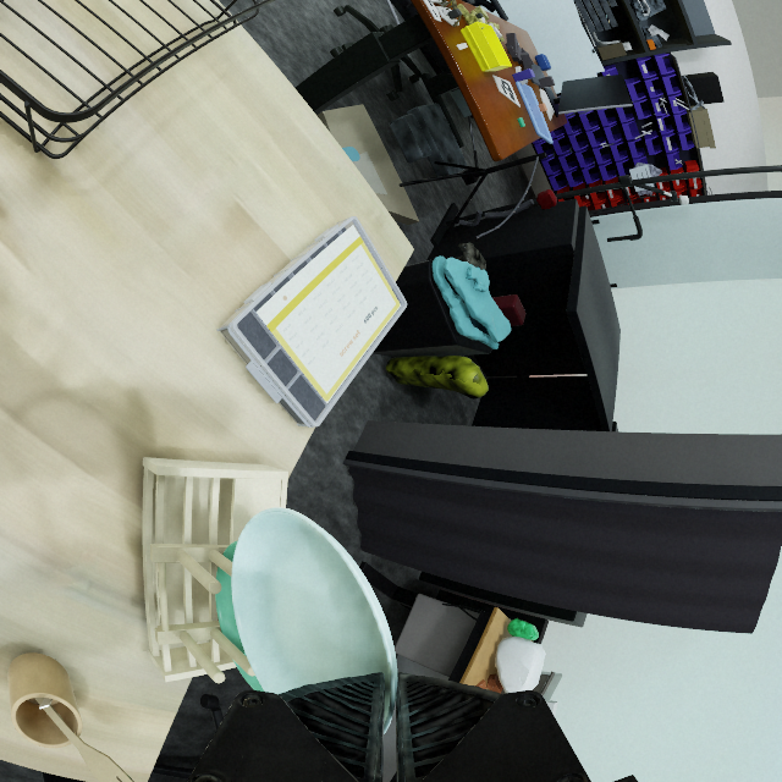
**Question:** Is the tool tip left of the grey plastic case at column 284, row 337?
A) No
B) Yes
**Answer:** A

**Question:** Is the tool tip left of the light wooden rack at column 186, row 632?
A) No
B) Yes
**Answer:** A

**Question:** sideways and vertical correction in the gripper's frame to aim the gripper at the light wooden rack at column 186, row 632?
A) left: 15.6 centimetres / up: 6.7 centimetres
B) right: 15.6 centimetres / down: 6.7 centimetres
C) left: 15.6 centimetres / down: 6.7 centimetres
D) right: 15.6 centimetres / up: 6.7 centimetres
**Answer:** C

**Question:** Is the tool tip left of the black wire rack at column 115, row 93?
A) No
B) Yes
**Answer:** A

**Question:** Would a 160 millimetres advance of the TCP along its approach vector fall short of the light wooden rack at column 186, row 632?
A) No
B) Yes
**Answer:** A

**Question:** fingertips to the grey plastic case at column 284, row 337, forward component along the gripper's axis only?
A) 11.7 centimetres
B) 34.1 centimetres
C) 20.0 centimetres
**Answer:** C

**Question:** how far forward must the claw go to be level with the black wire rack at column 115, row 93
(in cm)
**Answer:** 0.7 centimetres.

